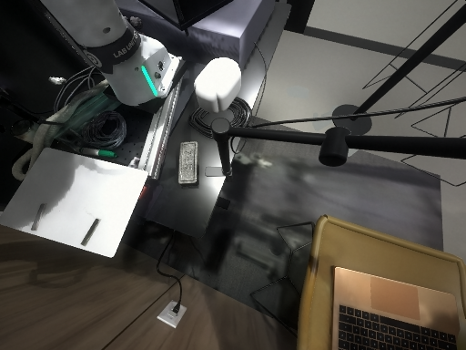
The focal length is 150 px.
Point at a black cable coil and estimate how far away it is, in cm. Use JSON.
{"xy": [240, 106], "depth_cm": 48.8}
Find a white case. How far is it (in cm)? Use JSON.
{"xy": [217, 97], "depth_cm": 41.7}
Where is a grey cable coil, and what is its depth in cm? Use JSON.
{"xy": [120, 136], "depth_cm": 44.6}
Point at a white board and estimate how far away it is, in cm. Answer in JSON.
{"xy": [76, 186], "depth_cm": 37.0}
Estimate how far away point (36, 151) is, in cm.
39.6
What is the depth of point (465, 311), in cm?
39.4
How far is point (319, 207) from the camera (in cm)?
123.1
